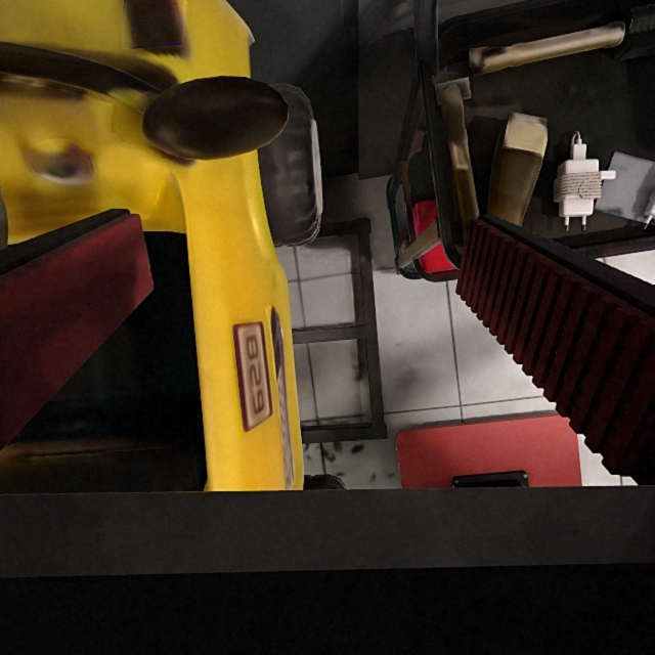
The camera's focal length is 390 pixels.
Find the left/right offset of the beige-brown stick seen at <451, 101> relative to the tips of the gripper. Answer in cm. right by 15.9 centimeters
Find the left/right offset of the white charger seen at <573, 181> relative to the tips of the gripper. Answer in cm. right by 28.9 centimeters
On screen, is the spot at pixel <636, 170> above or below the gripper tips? above
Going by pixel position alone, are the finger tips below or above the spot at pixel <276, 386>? above
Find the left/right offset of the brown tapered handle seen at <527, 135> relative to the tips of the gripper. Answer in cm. right by 23.2 centimeters
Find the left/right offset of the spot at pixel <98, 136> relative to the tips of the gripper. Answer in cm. left by 14.6 centimeters
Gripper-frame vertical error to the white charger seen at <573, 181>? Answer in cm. down by 2.5 centimeters
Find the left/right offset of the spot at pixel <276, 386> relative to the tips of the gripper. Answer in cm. left by 3.2 centimeters
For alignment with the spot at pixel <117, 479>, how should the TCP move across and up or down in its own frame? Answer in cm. left by 18.3 centimeters / down by 26.1 centimeters
